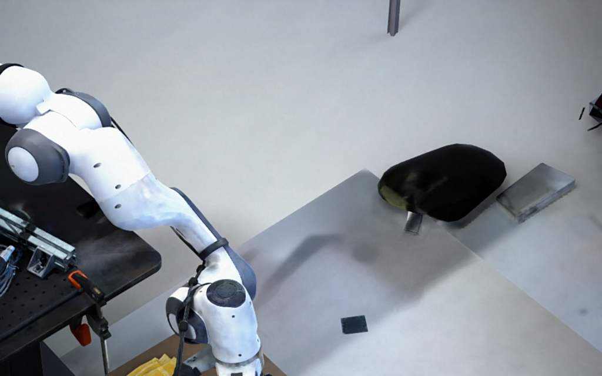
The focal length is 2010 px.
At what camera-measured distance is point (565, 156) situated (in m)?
5.346

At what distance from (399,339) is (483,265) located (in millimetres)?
335

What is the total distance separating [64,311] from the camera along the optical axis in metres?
3.897

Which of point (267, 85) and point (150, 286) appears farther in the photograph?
point (267, 85)

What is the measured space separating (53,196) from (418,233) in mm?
1301

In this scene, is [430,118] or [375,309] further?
[430,118]

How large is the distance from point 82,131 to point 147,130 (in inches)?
71.62

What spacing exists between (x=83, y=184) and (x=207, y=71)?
545 mm

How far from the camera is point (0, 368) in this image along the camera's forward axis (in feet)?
13.171

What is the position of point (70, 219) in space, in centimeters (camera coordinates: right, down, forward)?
(-46.7, 6.4, 407.2)

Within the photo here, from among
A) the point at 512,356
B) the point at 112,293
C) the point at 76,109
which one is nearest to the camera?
the point at 76,109

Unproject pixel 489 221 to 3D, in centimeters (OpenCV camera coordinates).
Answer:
(48.6, 8.6, 517.0)

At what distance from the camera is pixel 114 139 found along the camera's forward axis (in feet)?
11.542

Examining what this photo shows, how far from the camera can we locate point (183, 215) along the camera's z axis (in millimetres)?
3589

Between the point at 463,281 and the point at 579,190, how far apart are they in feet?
1.513

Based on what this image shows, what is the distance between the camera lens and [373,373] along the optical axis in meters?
4.801

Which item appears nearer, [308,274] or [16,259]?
[16,259]

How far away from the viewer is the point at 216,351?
3.568 m

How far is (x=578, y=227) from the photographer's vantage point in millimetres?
5163

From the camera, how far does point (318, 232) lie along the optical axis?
5.127 metres

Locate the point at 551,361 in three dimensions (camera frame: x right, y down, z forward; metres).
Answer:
(0.605, 0.418, 4.843)

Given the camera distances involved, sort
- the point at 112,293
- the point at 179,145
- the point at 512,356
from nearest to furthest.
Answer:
the point at 112,293, the point at 512,356, the point at 179,145

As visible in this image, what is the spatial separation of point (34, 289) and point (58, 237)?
158mm
